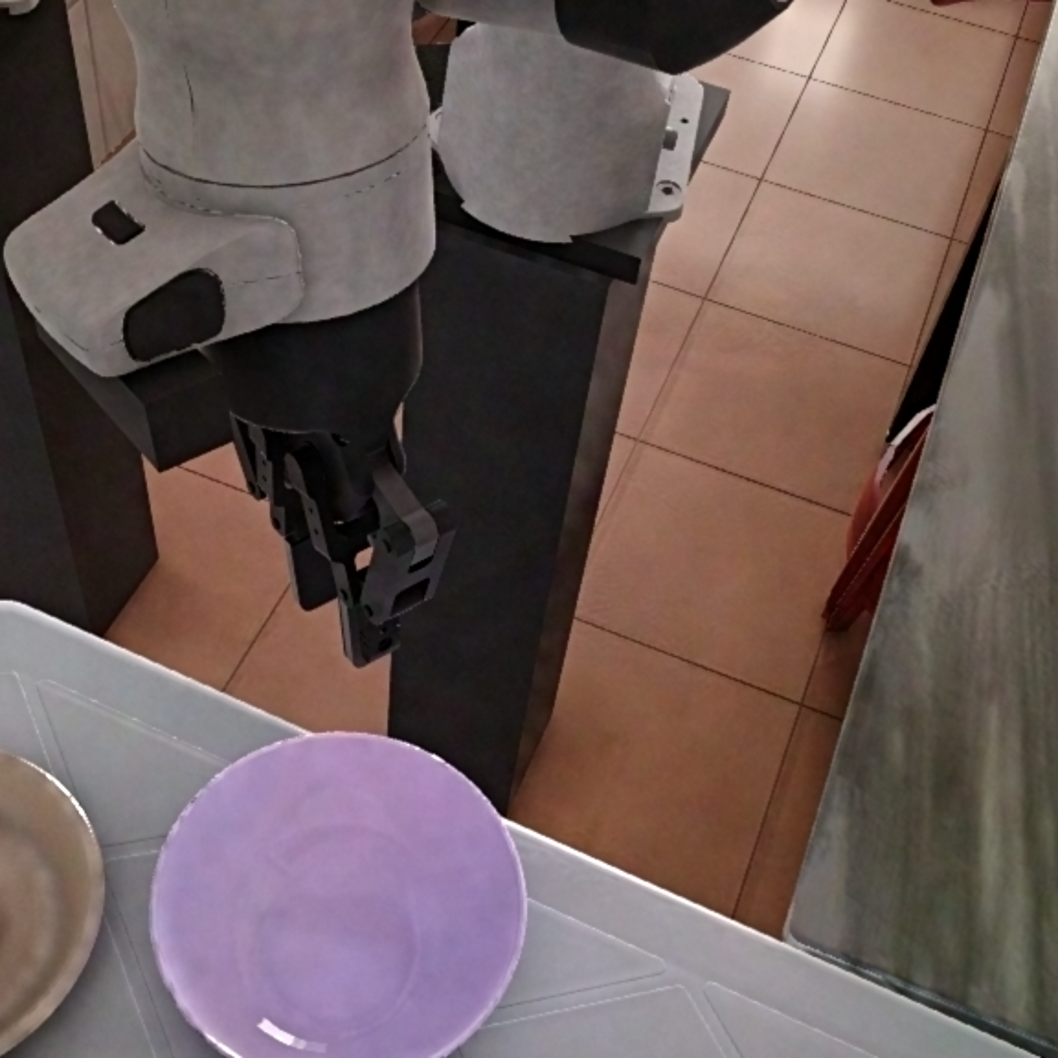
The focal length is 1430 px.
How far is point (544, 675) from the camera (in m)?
1.382
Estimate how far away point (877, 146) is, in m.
2.289
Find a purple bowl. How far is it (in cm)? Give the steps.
Position in the image: (417, 922)
Opposite edges: (151, 895), (525, 895)
Size in pixels = 525 - 151 = 374 px
Actual size ≈ 15.3 cm
Distance from the camera = focal length * actual size / size in pixels = 1430 * 15.3 / 374 = 58.5 cm
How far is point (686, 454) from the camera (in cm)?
185.5
